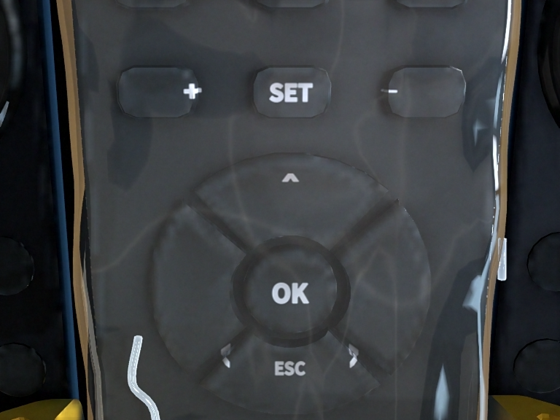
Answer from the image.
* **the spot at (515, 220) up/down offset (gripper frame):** 31 millimeters up
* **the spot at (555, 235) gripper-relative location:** 40 millimeters right, 29 millimeters up, 6 millimeters forward
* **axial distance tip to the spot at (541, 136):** 10 millimeters
